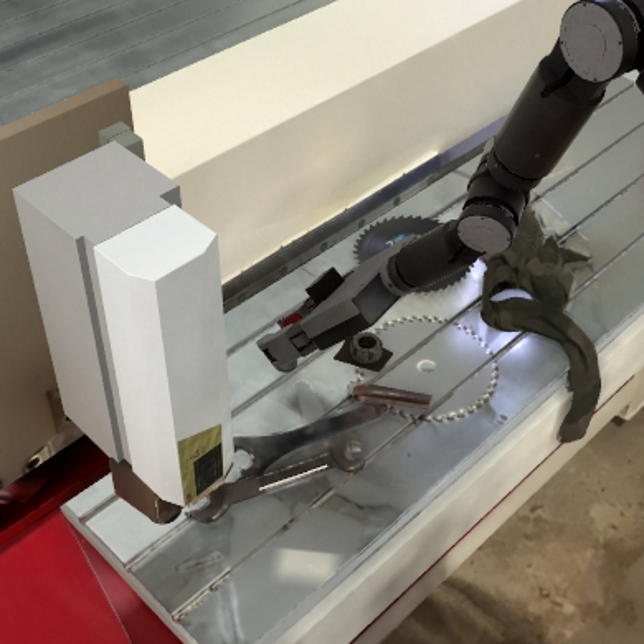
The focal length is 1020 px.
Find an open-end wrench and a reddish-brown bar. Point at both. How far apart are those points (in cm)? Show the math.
Open-end wrench: pixel (236, 491), depth ≈ 122.8 cm
Reddish-brown bar: pixel (420, 402), depth ≈ 133.6 cm
Difference in the image plane ≈ 24.7 cm
Depth difference = 133.6 - 122.8 = 10.8 cm
Straight-line distance = √(difference in the image plane² + depth difference²) = √(24.7² + 10.8²) = 27.0 cm
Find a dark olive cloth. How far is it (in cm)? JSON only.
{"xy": [530, 250], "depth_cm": 152.8}
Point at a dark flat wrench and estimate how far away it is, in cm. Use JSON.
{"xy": [269, 448], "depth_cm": 128.5}
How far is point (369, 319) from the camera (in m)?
1.116
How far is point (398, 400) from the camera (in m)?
1.338
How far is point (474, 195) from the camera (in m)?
1.037
